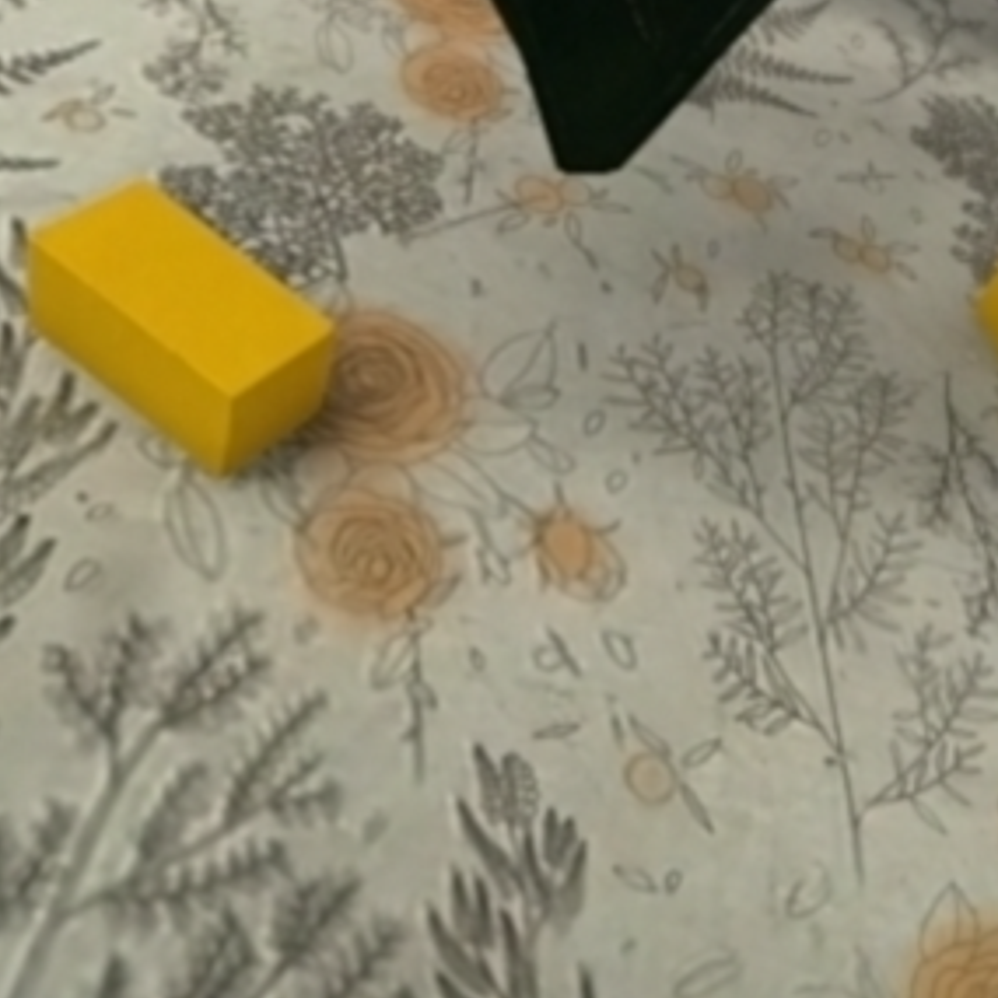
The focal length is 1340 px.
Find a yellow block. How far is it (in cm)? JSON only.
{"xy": [113, 309], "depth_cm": 23.5}
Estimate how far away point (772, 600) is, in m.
0.272
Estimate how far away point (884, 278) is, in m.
0.354
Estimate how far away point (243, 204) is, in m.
0.294
